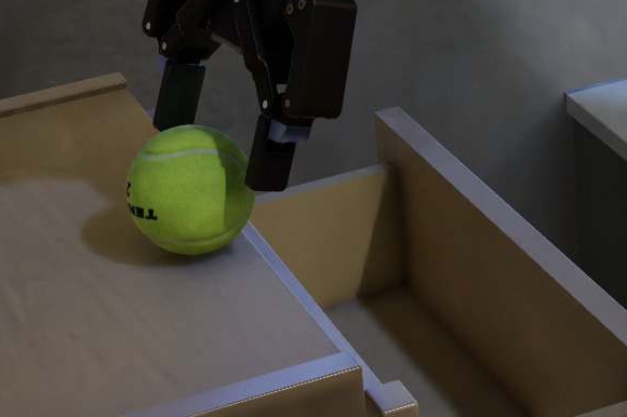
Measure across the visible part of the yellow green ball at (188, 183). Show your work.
Physical size ≈ 6.6 cm
Edge pixels: (175, 126), (204, 252)
Size in pixels = √((204 - 175)² + (252 - 126)²) = 129 px
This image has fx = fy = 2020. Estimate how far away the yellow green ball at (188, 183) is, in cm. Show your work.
Depth = focal length × physical size / size in pixels = 2020 × 6.6 / 129 = 103.3 cm
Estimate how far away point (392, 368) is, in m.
1.26
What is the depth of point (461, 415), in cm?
120.8
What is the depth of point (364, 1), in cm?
139.6
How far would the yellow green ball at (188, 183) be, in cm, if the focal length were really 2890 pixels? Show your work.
Depth = focal length × physical size / size in pixels = 2890 × 6.6 / 129 = 147.9 cm
